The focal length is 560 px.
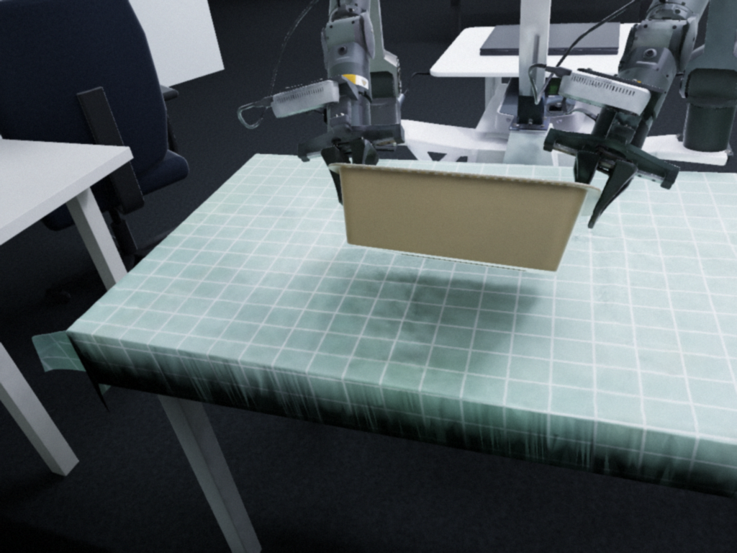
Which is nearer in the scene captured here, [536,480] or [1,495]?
[536,480]

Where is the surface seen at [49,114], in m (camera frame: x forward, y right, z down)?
(1.552, -0.879, -0.445)

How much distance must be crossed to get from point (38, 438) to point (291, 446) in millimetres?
627

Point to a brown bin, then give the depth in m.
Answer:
[397,207], 0.639 m

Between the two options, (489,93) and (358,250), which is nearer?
(358,250)

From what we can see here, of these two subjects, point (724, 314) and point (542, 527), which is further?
point (542, 527)

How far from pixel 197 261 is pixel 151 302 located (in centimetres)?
11.2

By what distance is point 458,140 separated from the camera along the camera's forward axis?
1.287m

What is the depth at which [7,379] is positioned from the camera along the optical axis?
1.304 meters

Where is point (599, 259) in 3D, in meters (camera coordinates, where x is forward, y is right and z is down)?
(0.818, 0.336, -0.025)

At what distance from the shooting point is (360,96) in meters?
0.726

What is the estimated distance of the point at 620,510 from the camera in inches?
49.79

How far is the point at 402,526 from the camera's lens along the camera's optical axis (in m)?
1.288

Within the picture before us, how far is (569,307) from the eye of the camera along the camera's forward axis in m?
0.741

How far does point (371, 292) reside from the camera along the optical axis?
81.0 centimetres

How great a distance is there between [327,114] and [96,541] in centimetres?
119.0

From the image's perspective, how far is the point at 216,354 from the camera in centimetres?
73.7

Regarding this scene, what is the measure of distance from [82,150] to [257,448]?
88.1cm
